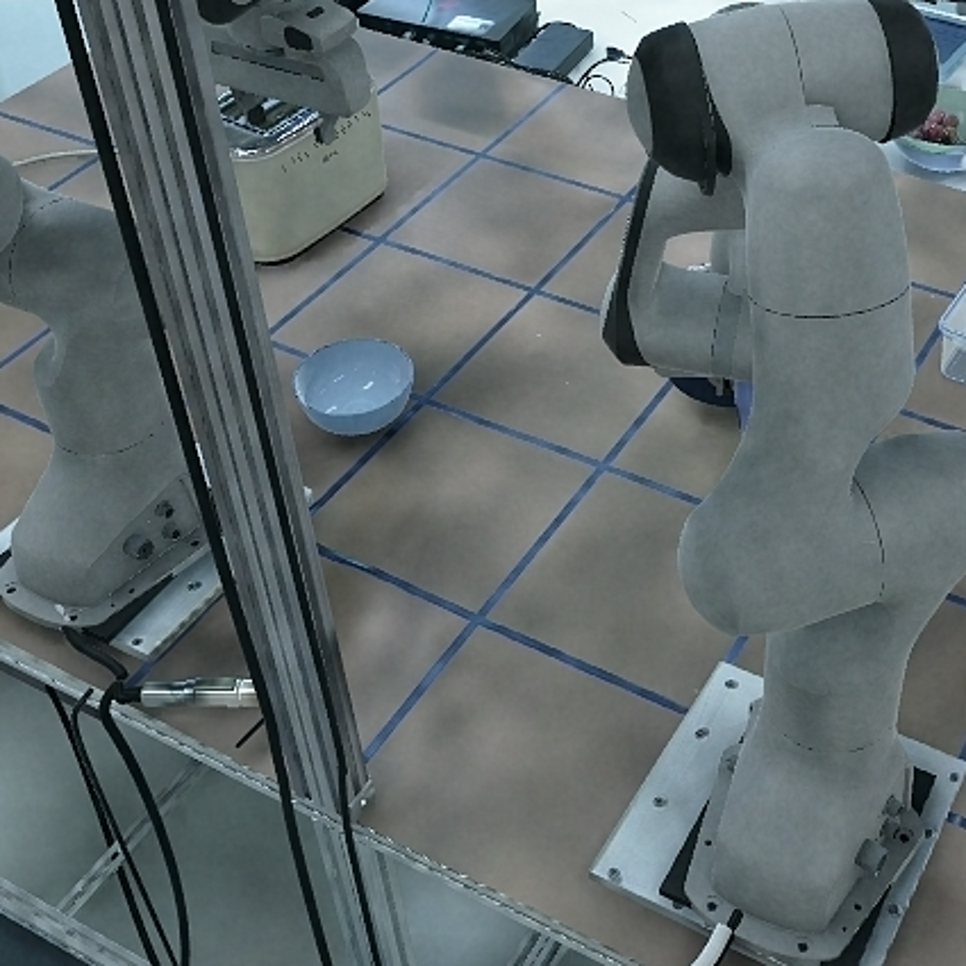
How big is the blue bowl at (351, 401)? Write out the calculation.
True size ≈ 13.8 cm
Edges: (293, 386), (410, 386)
Apparent size = 410 - 293 = 117 px
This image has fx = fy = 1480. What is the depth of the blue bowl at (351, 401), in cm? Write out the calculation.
Distance = focal length * true size / apparent size = 1480 * 13.8 / 117 = 174.6 cm
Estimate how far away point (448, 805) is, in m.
1.307
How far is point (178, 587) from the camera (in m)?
1.480
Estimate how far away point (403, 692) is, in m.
1.402
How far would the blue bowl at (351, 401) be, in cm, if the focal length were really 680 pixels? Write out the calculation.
Distance = focal length * true size / apparent size = 680 * 13.8 / 117 = 80.2 cm
